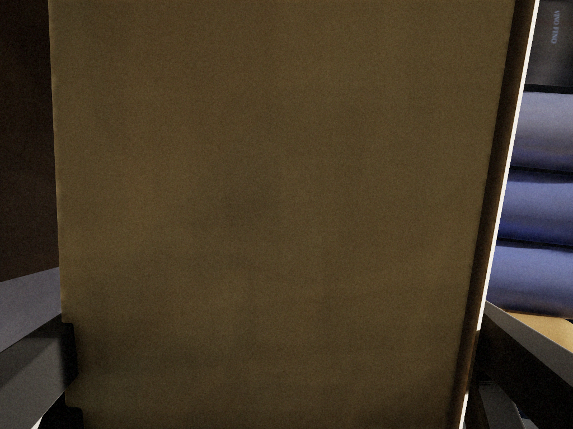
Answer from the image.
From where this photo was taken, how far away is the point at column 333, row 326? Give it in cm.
roughly 9.7 centimeters
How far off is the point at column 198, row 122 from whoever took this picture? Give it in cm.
roughly 8.8 centimeters
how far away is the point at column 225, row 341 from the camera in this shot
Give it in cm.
roughly 9.8 centimeters
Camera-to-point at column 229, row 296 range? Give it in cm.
roughly 9.6 centimeters
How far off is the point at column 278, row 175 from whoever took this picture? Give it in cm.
roughly 9.0 centimeters
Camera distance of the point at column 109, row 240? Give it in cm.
roughly 9.4 centimeters
